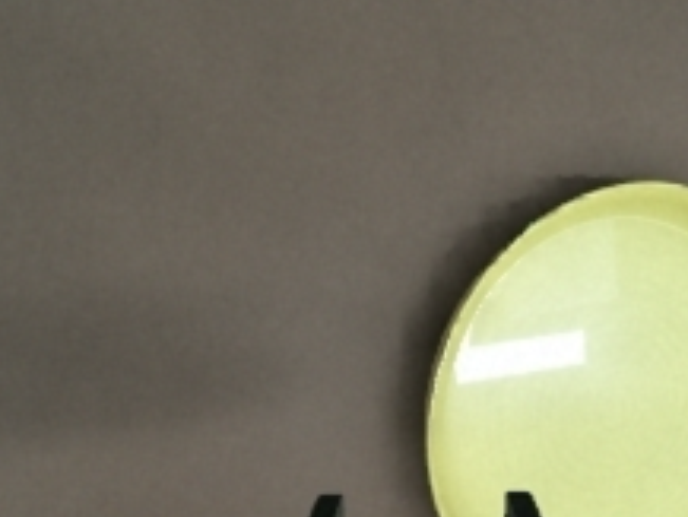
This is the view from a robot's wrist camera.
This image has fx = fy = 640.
Say the depth of the point at (394, 71).
0.235 m, roughly.
Find the depth of the point at (201, 236).
Looks like 0.222 m.
Roughly how far is the point at (394, 71) from the point at (350, 337) in the actual scene?
Around 0.094 m.
